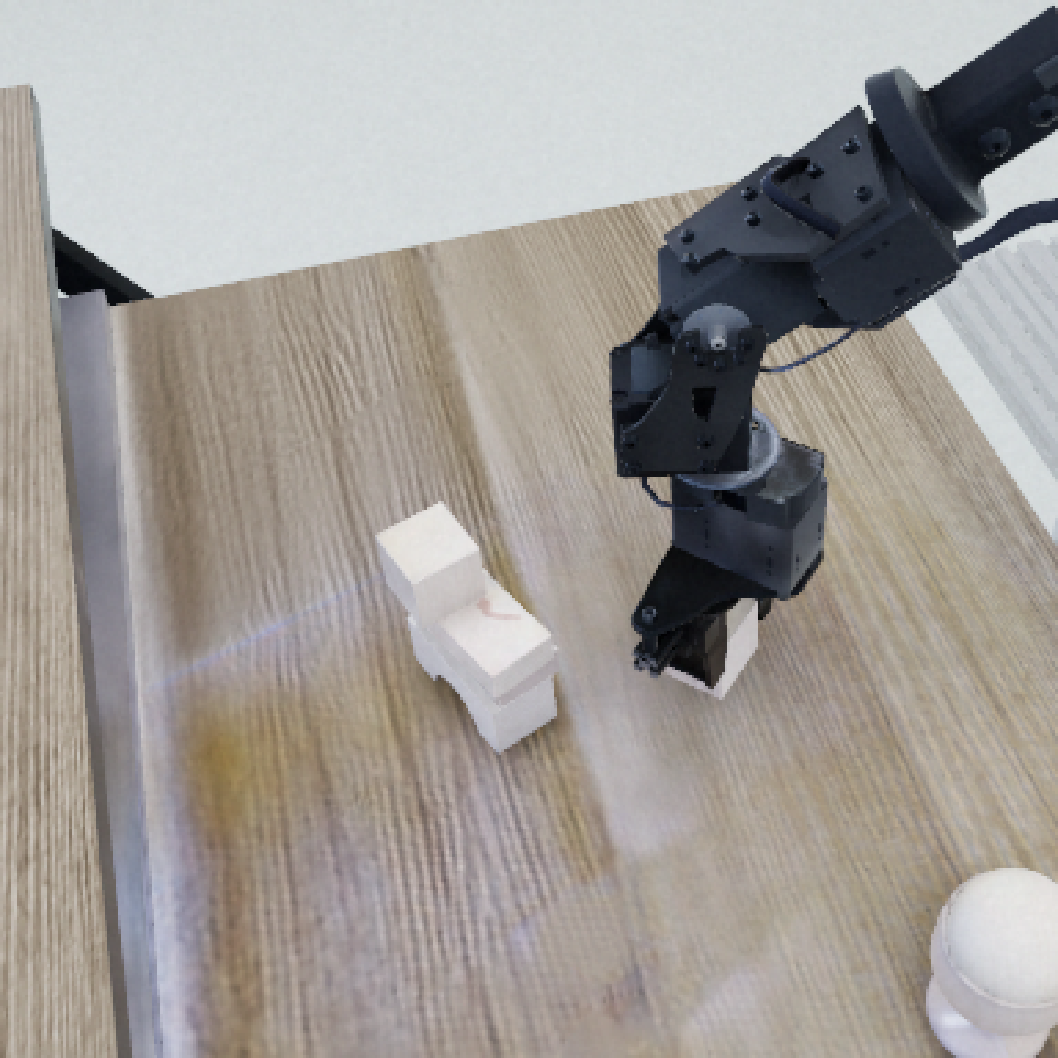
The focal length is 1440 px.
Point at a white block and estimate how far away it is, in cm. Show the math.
Pixel: (439, 555)
Opposite edges: (407, 519), (457, 609)
Span in pixels = sqrt((457 - 407)**2 + (609 - 519)**2) = 103 px
Real span ~ 3.9 cm
Depth = focal length * real span / span in pixels = 1440 * 3.9 / 103 = 54.5 cm
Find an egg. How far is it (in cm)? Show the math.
Pixel: (1012, 946)
Opposite edges: (1016, 868), (1016, 1002)
Span in pixels = 1002 - 868 = 134 px
Real span ~ 4.0 cm
Depth = focal length * real span / span in pixels = 1440 * 4.0 / 134 = 43.0 cm
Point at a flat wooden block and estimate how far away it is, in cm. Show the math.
Pixel: (513, 635)
Opposite edges: (463, 606), (531, 674)
Span in pixels = sqrt((531 - 463)**2 + (674 - 606)**2) = 96 px
Real span ~ 3.7 cm
Depth = focal length * real span / span in pixels = 1440 * 3.7 / 96 = 55.5 cm
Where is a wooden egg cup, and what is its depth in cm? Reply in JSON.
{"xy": [1004, 1031], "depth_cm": 45.6}
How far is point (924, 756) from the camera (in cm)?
57.3
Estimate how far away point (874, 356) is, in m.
0.730
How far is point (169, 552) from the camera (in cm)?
65.7
